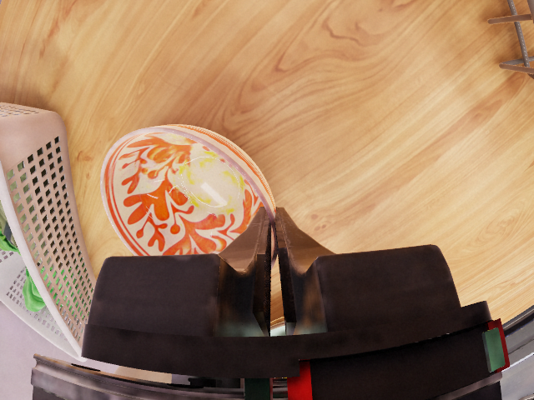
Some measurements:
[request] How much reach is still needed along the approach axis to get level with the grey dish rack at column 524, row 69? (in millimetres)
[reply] Approx. 23 mm
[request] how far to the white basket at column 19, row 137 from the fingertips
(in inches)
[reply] Approx. 7.9 in
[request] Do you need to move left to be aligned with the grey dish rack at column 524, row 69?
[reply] Nope
